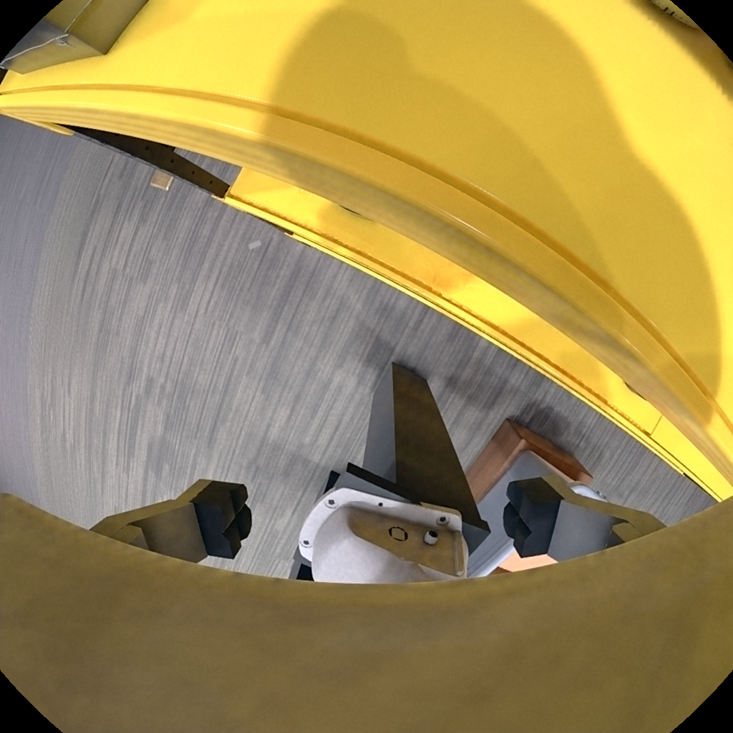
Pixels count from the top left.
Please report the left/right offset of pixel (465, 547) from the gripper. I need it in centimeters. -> Should be 11.1 cm right.
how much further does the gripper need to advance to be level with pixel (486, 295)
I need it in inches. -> Approximately 15.7 in.
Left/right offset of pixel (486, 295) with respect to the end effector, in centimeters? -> My estimate is 16.3 cm right.
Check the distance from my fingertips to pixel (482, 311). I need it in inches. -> Around 17.2 in to pixel (482, 311).
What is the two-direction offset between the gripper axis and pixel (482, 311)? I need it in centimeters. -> You'd move 15.7 cm right and 7.9 cm up.
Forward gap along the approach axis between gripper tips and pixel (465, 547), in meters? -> About 0.244 m, forward only.
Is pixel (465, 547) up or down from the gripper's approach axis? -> You'd move down.
